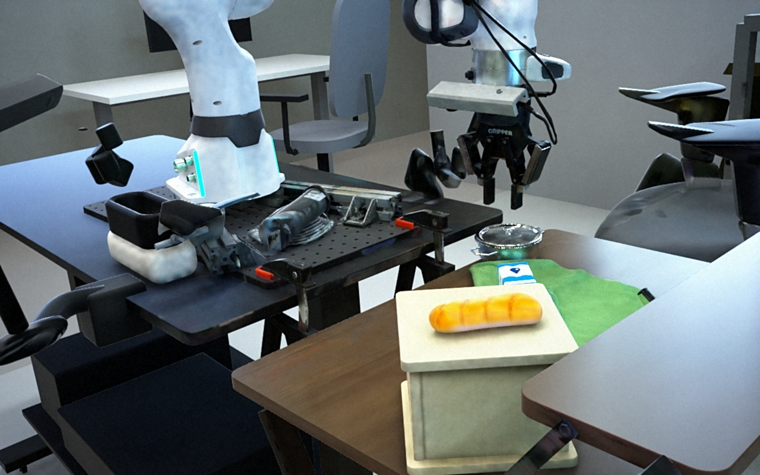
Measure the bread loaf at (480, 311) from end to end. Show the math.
True size ≈ 10.0 cm
Edge pixels: (428, 318), (541, 305)
Apparent size = √((541 - 428)² + (318 - 305)²) = 114 px
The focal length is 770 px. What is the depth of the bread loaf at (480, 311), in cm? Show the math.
Depth = focal length · true size / apparent size = 770 · 10.0 / 114 = 67.5 cm
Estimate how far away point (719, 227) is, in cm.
171.7
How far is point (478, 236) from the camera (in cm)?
114.1
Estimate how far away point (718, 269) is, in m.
0.725
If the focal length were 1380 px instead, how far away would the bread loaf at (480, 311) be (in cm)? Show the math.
Depth = focal length · true size / apparent size = 1380 · 10.0 / 114 = 121.1 cm
